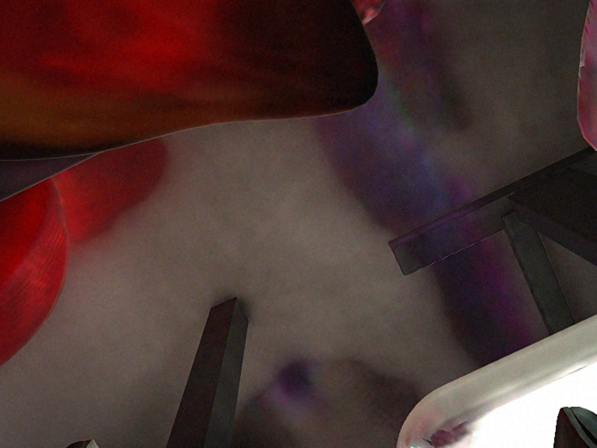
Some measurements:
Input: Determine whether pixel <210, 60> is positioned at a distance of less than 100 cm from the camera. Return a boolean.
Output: true
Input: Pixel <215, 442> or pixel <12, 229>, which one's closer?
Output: That's pixel <215, 442>.
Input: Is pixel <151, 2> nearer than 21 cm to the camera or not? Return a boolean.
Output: false
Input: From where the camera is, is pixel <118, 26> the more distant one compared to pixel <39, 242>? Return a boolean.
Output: false
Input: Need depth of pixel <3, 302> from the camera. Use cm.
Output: Somewhere near 85.9 cm.
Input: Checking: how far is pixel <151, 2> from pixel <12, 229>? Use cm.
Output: Roughly 43.7 cm.
